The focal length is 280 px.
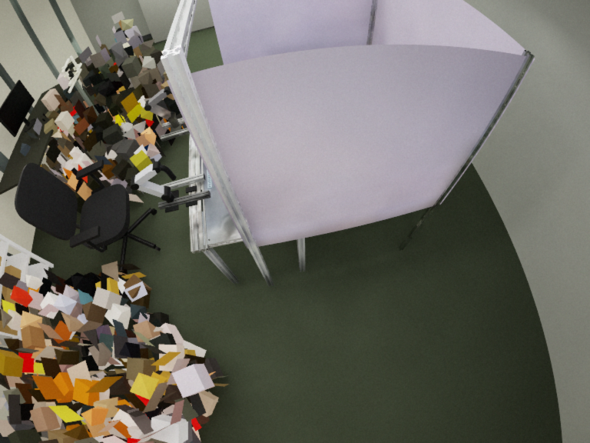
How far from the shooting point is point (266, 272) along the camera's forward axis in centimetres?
170.4

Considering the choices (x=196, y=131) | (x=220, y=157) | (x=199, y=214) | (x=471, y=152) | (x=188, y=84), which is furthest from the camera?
(x=199, y=214)

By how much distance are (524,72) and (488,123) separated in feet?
0.883

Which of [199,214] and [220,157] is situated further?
[199,214]

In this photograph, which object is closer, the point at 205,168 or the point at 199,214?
the point at 199,214

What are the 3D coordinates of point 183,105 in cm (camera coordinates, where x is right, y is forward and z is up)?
(-24.3, 55.7, 25.3)

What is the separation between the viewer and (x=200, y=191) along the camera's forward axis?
58.45 inches

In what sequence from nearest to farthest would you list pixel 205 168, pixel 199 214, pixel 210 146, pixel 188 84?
pixel 188 84 → pixel 210 146 → pixel 199 214 → pixel 205 168

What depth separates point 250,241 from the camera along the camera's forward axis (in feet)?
4.229

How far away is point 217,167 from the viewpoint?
2.526ft

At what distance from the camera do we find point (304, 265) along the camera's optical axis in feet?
6.347

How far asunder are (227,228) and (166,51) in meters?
1.002

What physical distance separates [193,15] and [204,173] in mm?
1012

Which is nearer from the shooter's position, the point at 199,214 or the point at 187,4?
the point at 187,4

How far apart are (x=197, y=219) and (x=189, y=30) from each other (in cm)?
101.3

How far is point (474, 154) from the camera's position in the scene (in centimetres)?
104.6

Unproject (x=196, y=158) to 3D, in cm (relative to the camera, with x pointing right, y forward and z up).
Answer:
(-58.8, 160.1, 37.3)

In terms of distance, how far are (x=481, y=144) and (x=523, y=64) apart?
1.395 feet

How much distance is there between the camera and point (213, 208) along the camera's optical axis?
1.435 metres

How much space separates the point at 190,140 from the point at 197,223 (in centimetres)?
60.1

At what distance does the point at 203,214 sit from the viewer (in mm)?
1420

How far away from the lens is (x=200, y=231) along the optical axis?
137.7cm

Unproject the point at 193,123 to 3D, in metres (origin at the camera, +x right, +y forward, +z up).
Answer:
(-0.237, 0.609, 0.228)
